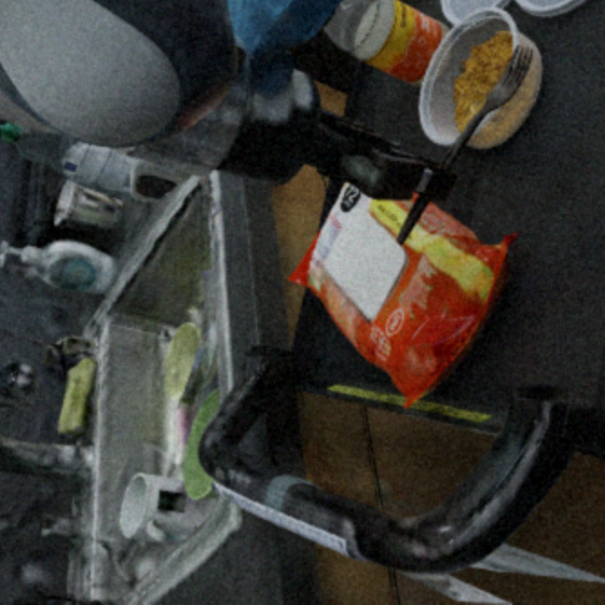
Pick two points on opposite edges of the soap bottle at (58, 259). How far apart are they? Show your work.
Physical size ≈ 7.3 cm
Opposite edges: (53, 286), (62, 241)
Size in the image = √((62 − 53)² + (286 − 241)²) = 46 px
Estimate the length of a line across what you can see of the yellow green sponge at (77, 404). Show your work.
Physical size ≈ 12.2 cm
Opposite edges: (72, 440), (85, 358)
Size in the image = √((85 − 72)² + (440 − 358)²) = 83 px
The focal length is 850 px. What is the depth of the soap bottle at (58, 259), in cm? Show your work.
Depth = focal length × physical size ÷ size in the image = 850 × 7.3 ÷ 46 = 134.9 cm
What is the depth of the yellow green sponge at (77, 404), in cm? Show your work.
Depth = focal length × physical size ÷ size in the image = 850 × 12.2 ÷ 83 = 124.9 cm
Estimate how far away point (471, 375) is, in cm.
66.1
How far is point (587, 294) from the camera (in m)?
0.585
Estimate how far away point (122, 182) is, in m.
1.285
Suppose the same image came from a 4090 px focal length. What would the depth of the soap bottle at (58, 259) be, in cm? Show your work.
Depth = focal length × physical size ÷ size in the image = 4090 × 7.3 ÷ 46 = 649.1 cm
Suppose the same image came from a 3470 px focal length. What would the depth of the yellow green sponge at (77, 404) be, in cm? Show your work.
Depth = focal length × physical size ÷ size in the image = 3470 × 12.2 ÷ 83 = 510.0 cm
